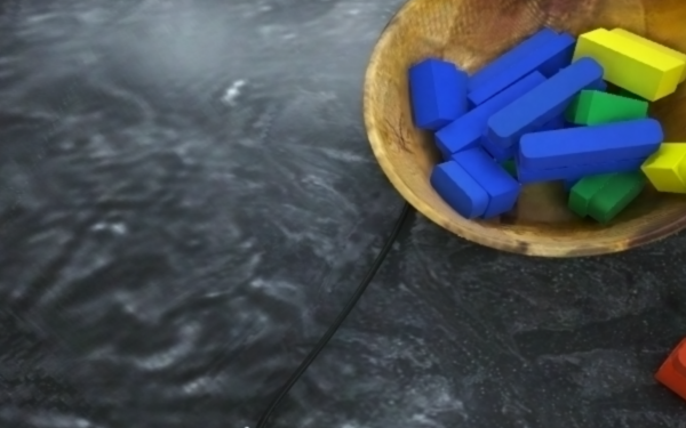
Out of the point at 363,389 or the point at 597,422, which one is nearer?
the point at 597,422

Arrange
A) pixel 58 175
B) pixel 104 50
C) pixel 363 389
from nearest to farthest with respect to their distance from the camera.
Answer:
pixel 363 389 < pixel 58 175 < pixel 104 50

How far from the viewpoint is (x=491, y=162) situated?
0.70 m

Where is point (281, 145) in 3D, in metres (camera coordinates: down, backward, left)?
(-0.075, -0.788, 0.067)

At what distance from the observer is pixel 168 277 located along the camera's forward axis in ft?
2.41

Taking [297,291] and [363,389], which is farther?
[297,291]

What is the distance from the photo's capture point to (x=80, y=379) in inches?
27.55

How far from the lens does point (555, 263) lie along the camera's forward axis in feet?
2.23

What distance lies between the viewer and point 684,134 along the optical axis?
0.69 metres

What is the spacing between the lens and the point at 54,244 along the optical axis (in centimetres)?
77.5

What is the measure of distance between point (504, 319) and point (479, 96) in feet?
0.75

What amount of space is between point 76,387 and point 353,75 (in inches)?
17.39

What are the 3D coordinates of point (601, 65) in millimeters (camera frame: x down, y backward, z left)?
(-147, -712, -256)

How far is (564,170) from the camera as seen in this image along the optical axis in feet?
2.18

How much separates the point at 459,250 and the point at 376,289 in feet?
0.29

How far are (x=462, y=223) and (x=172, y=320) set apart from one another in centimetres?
30.4

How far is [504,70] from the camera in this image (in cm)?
74.8
